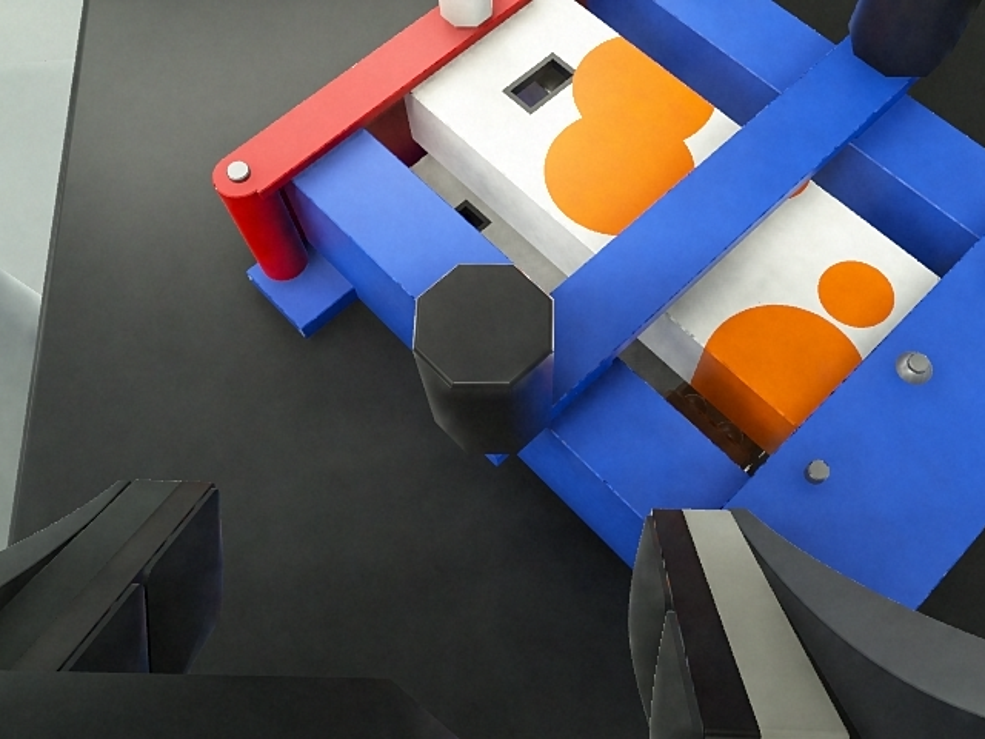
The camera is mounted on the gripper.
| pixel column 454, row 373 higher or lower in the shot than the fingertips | higher |
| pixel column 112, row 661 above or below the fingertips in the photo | below |
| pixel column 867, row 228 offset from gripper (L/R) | right by 0.085 meters |
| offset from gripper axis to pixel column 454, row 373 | right by 0.001 meters, up by 0.017 meters |
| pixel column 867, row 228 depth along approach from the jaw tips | 0.091 meters |
